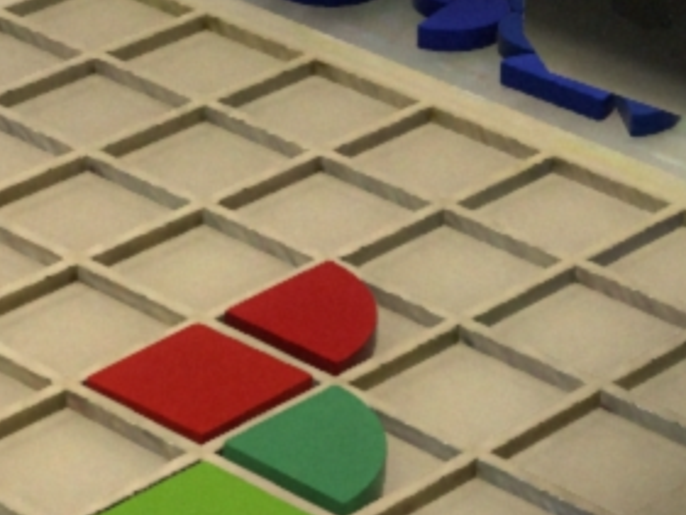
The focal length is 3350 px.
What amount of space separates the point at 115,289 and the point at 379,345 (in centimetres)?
4.5

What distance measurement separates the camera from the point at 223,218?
1.855 feet

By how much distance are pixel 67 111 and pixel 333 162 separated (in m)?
0.06

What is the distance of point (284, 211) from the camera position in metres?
0.57

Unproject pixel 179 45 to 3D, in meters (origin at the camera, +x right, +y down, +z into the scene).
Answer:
(-0.031, -0.040, 0.636)

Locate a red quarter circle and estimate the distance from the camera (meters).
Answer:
(333,308), 0.533 meters

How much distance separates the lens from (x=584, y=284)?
1.811ft

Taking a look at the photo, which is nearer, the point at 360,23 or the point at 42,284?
the point at 42,284

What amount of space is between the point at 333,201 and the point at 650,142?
67 mm

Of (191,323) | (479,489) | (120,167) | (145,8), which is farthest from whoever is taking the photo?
(145,8)

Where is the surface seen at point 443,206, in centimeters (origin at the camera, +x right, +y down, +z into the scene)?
(1.7, -0.9, 57.0)

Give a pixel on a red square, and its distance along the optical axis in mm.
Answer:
(198, 364), 516 mm

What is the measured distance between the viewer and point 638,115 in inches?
23.96

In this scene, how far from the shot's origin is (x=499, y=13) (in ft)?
2.13

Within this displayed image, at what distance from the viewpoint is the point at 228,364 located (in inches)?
20.34

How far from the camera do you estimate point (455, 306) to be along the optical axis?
54.5 centimetres

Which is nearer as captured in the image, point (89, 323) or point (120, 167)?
point (89, 323)

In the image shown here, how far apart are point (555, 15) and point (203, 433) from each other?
0.30 m

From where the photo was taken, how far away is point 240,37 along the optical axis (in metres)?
0.64
